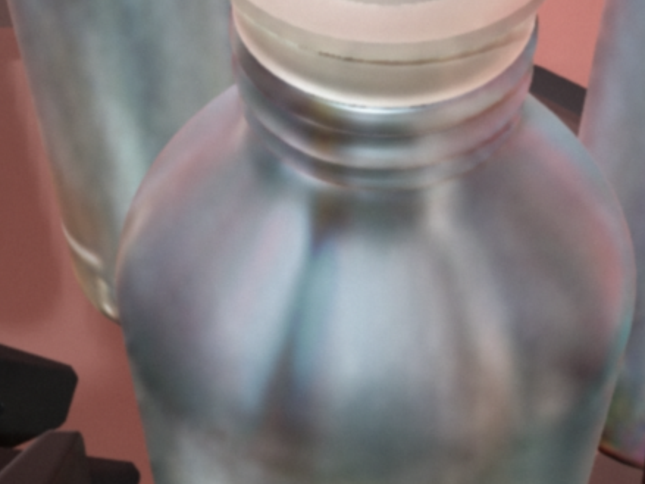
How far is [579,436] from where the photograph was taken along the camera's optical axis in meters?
0.168

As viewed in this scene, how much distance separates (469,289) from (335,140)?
24mm

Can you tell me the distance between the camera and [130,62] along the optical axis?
0.933 ft

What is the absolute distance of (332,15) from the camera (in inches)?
4.97

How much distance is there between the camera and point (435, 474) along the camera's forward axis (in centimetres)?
15.5

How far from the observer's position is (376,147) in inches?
5.45

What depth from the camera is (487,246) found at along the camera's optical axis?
0.150 meters

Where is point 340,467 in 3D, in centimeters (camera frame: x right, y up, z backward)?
(0.2, -2.5, -15.4)

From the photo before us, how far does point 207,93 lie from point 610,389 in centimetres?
14.7

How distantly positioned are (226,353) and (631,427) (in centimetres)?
19.0

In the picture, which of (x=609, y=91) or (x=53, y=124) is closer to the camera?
(x=609, y=91)

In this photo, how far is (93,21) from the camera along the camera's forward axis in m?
0.277

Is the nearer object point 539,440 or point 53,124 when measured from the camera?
point 539,440

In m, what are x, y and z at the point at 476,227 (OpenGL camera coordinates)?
(0.017, 0.002, -0.149)

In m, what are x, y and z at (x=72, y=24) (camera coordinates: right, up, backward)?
(-0.051, 0.044, -0.280)

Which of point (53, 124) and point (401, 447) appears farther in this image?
point (53, 124)

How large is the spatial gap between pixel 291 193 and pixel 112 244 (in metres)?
0.193

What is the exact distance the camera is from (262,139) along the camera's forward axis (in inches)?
5.78

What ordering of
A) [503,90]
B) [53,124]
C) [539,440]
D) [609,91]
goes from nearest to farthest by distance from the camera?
[503,90]
[539,440]
[609,91]
[53,124]

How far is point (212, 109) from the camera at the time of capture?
0.558ft

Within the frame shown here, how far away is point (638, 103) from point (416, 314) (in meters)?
0.122

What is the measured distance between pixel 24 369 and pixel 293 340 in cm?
12.5

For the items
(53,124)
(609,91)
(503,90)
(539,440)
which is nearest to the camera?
(503,90)
